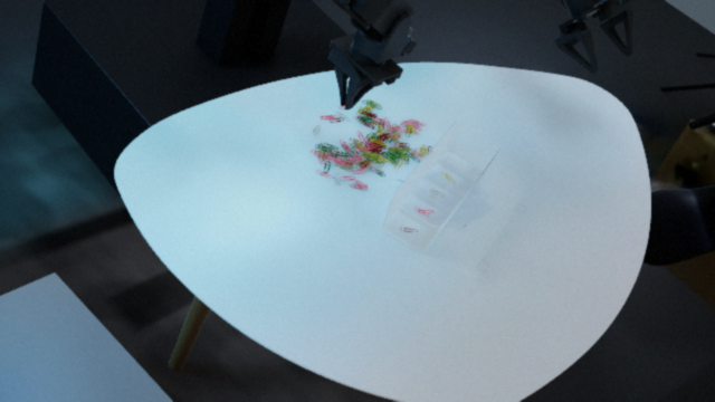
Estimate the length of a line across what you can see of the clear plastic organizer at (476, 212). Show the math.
Actual size ≈ 17.4 cm
Opposite edges: (413, 169), (503, 227)
Apparent size = √((503 − 413)² + (227 − 169)²) = 107 px
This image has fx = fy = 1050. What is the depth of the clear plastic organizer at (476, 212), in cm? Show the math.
Distance = focal length × actual size / apparent size = 1050 × 17.4 / 107 = 170.7 cm
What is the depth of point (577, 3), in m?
1.815
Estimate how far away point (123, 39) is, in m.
2.063
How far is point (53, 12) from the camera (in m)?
2.058
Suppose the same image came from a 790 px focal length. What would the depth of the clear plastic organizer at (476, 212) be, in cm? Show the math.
Distance = focal length × actual size / apparent size = 790 × 17.4 / 107 = 128.5 cm
